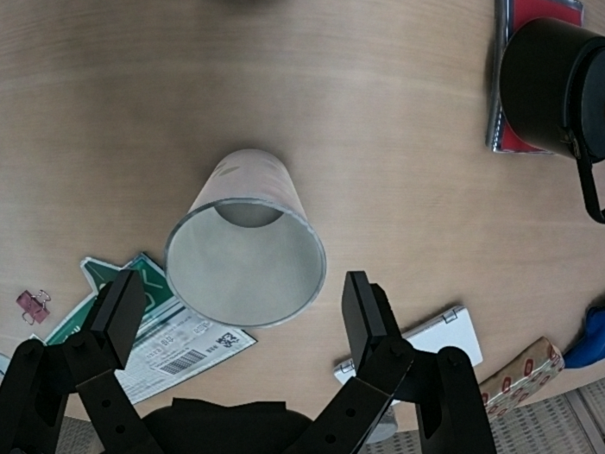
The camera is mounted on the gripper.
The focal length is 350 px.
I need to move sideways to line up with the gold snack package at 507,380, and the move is 31.7 cm right.
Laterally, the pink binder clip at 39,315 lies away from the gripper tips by 21.6 cm left.
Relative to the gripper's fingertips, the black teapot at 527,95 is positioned 16.3 cm right, 8.1 cm up and 5.7 cm forward.
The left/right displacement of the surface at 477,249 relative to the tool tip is 19.1 cm right.
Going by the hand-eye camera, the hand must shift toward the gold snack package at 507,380 down.
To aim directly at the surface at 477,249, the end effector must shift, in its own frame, down.
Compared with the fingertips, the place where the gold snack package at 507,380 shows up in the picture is lower.
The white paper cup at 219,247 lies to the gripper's left.
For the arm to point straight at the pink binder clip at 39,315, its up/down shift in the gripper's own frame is 13.2 cm down.
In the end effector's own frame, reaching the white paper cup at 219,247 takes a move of 1.8 cm left, 2.6 cm down and 6.2 cm forward.
